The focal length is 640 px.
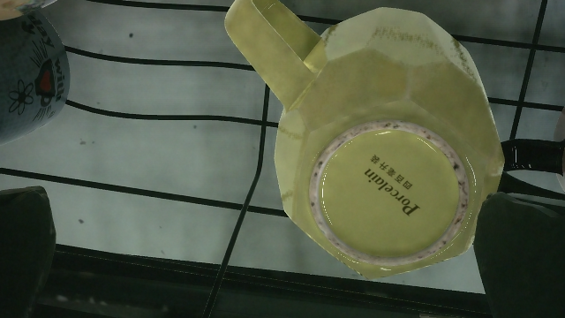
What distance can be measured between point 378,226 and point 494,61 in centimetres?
15.1

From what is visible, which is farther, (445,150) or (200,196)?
(200,196)

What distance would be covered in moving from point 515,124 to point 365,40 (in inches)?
4.34

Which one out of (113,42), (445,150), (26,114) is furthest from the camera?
(113,42)

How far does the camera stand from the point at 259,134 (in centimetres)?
34.1

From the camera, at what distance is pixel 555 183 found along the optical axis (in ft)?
1.073

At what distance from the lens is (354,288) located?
0.390 meters

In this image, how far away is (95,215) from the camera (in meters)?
0.376

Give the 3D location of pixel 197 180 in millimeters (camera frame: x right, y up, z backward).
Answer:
(-48, -12, -357)

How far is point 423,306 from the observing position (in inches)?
9.33

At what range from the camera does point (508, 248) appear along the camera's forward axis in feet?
0.372

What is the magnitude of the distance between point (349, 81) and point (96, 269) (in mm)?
276

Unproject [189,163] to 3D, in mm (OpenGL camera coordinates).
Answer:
(-52, -3, -354)

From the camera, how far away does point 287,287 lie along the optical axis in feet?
0.794

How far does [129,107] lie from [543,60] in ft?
0.698

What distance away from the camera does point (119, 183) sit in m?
0.365

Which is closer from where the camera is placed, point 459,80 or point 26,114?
point 459,80
